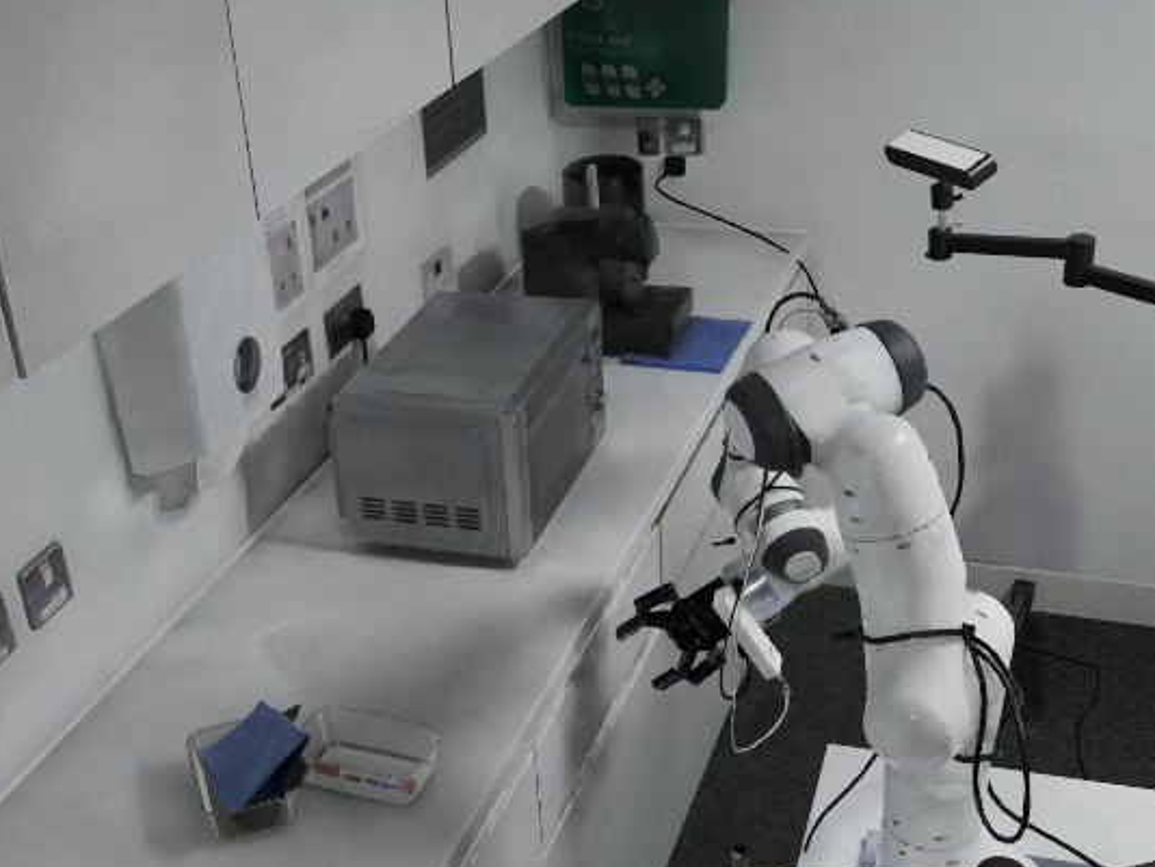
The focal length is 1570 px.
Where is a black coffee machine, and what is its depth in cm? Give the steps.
Pixel: (587, 254)
Endpoints: (542, 214), (678, 339)
Apparent size = √((678 - 542)² + (339 - 214)²) = 185 px
Physical size ≈ 34.7 cm
Depth = focal length × physical size / apparent size = 1570 × 34.7 / 185 = 294.5 cm
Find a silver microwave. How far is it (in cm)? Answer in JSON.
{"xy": [470, 403], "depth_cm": 222.4}
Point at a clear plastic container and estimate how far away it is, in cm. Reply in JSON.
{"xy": [381, 751], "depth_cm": 194.8}
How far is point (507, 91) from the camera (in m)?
3.253
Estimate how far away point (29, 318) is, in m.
1.434
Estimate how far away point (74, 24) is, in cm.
144.7
